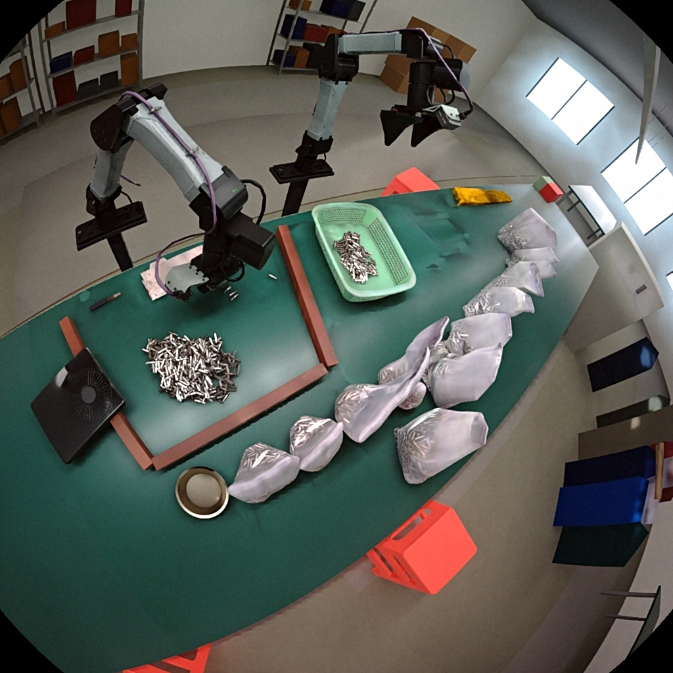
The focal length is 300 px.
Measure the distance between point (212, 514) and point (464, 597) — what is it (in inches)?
67.20

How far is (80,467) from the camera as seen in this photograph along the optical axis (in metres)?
0.402

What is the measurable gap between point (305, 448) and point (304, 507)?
160 millimetres

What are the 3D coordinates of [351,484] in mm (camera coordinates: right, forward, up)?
(33, 578, -313)

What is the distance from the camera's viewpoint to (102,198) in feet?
1.512

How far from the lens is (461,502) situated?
54.92 inches

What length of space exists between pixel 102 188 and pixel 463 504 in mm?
1989

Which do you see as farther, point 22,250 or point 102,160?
point 22,250

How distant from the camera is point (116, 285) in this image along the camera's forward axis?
0.565 metres

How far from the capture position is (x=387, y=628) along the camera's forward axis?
0.993m

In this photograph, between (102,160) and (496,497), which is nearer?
(102,160)

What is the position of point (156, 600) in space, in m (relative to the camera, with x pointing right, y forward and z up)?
(-0.357, 0.348, -0.524)

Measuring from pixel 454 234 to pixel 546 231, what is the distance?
0.408m

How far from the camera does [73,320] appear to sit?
500 millimetres

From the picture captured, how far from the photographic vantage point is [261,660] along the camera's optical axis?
76.7cm

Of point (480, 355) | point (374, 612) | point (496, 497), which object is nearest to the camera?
point (480, 355)

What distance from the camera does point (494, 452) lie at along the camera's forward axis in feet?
5.202
